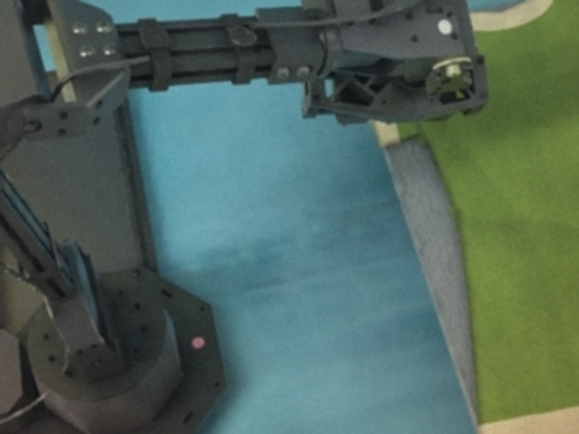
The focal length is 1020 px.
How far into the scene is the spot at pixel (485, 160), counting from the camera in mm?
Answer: Around 952 millimeters
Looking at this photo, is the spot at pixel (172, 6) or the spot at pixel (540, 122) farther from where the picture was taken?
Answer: The spot at pixel (172, 6)
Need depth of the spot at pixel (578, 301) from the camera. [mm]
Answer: Around 868 millimeters
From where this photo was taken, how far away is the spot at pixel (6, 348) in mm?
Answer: Around 921 millimeters
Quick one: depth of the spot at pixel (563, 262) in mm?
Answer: Around 888 millimeters
